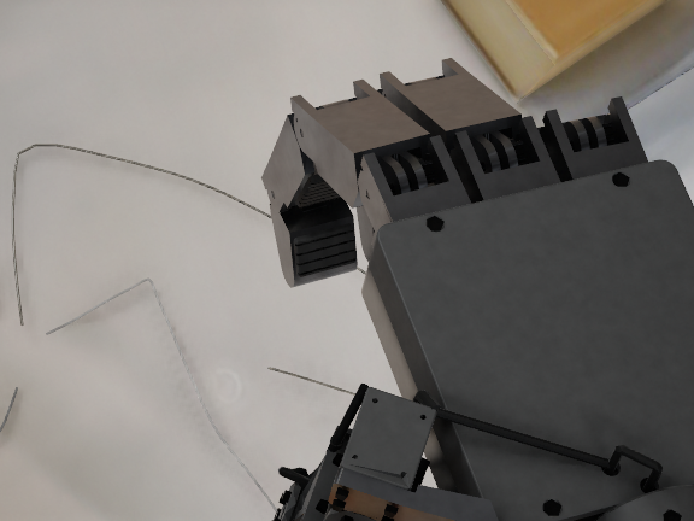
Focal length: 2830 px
**Question:** If you measured straight from the point at <584, 52> to the point at <515, 127> with a ruler, what would you get?
**Answer:** 31 cm.

**Question:** closer one? the point at <515, 127> / the point at <584, 52>
**Answer:** The point at <515, 127>.

**Question:** From this vantage point, how far off is the point at <386, 427>?
**Answer:** 77 cm.

**Question:** How far off is the point at <345, 461> from whoever took this picture?
**Answer:** 76 cm.

**Question:** Give me the depth of the point at <500, 238>.
**Answer:** 82 cm.

**Question:** Distance of the point at <672, 502> from the lens?
**Answer:** 77 cm.

